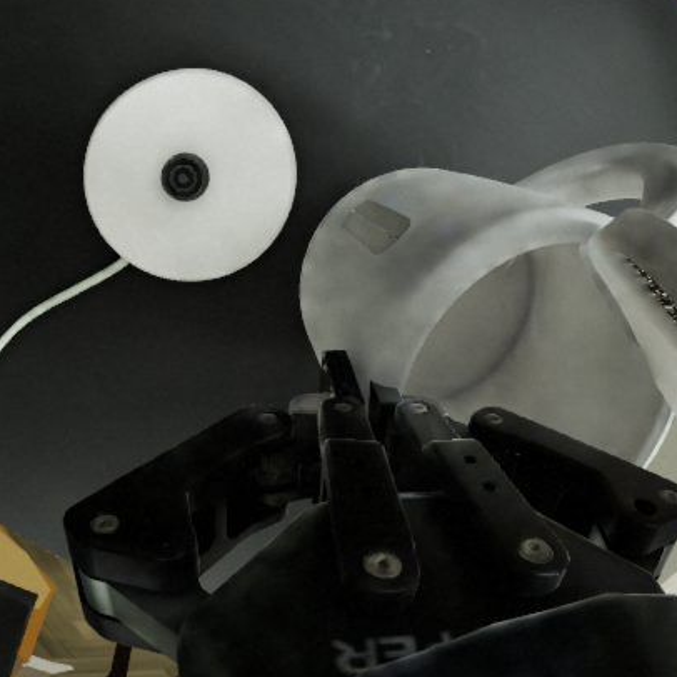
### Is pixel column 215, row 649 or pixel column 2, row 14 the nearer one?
I'd say pixel column 215, row 649.

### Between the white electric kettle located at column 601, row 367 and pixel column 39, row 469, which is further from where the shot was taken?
Looks like pixel column 39, row 469.

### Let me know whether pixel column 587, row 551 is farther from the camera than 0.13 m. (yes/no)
no

